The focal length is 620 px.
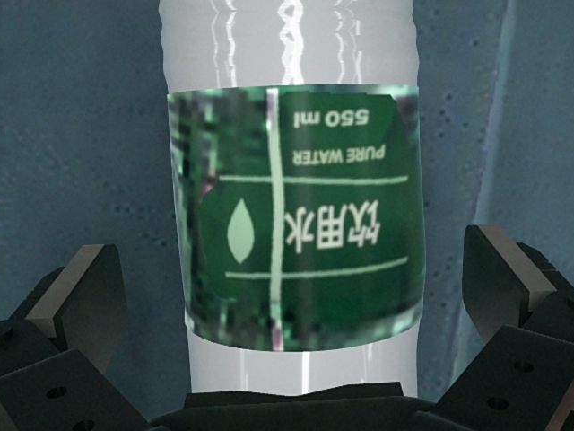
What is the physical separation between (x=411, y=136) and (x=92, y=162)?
0.341ft

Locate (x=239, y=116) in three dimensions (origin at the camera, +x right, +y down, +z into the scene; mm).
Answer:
(-10, -21, 133)

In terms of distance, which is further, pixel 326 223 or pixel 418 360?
pixel 418 360

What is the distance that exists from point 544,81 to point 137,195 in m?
0.133

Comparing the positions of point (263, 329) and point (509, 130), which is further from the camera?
point (509, 130)

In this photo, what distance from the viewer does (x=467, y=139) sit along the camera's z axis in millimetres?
194

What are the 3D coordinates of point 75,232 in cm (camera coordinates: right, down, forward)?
(-6.7, 0.5, 20.0)

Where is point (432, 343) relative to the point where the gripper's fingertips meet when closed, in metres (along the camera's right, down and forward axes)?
(0.047, 0.031, 0.050)

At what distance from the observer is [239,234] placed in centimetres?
13.7

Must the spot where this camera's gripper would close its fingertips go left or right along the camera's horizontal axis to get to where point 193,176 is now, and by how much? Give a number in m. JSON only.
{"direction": "left", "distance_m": 0.023}

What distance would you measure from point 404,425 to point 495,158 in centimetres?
14.5

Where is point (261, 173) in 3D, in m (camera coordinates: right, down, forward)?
(-0.005, -0.009, 0.133)

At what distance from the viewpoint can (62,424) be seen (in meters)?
0.074

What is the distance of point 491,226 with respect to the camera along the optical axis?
14.0 centimetres

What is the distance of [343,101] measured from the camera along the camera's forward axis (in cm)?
13.1

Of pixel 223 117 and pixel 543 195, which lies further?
pixel 543 195

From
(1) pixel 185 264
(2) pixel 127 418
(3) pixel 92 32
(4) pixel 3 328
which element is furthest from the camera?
(3) pixel 92 32

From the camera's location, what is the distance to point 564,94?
19.1 cm

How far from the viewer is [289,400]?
8.7 centimetres

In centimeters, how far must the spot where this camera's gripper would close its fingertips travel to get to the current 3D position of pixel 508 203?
8.3

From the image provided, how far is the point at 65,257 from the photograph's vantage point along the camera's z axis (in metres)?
0.201

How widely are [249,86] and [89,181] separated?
0.088m

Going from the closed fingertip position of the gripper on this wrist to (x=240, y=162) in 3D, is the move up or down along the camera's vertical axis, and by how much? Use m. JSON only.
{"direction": "up", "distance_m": 0.023}

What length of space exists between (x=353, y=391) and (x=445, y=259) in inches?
4.73

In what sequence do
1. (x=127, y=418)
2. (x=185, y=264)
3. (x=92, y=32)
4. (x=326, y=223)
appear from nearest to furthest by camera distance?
(x=127, y=418) → (x=326, y=223) → (x=185, y=264) → (x=92, y=32)

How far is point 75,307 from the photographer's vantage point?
11.9 cm

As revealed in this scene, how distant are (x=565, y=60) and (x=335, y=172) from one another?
0.103 metres
